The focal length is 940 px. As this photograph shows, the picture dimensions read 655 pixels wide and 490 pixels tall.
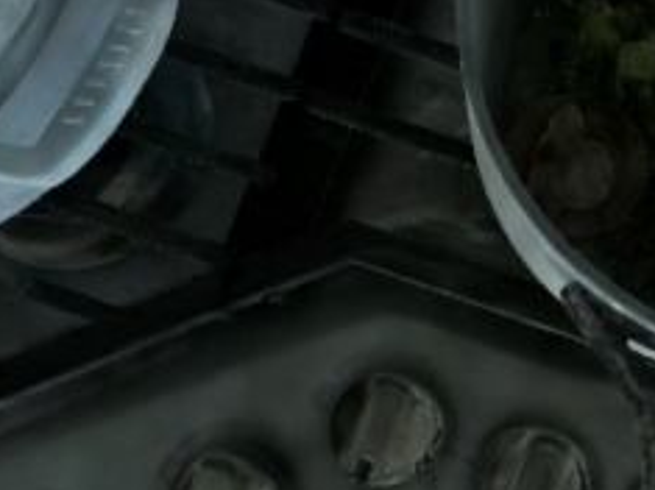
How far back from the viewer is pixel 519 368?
1.243ft

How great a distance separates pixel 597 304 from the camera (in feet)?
0.793

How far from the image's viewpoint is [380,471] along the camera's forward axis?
33.8 cm

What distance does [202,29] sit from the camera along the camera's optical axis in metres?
0.453

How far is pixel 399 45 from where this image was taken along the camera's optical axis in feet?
1.219

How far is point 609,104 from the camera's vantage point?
0.315 metres

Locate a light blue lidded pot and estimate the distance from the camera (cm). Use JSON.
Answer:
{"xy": [82, 87], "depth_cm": 27.4}

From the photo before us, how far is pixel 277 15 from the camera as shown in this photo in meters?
0.448

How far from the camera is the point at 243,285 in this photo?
1.198 feet

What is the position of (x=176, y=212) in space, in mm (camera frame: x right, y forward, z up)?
(-64, 436, 14)

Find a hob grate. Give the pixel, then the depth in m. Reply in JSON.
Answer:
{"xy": [160, 324], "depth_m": 0.368}

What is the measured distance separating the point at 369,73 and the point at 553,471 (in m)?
0.179

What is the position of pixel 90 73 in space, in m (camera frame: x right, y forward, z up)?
(-0.062, 0.275, 0.046)
